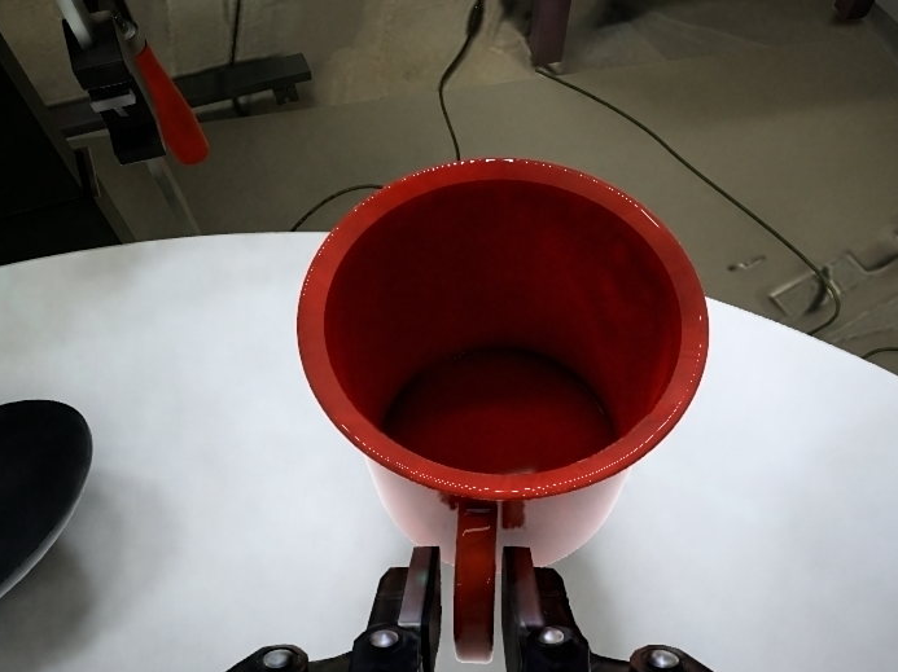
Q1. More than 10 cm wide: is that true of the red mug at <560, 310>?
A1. No.

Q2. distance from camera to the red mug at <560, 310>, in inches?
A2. 8.8

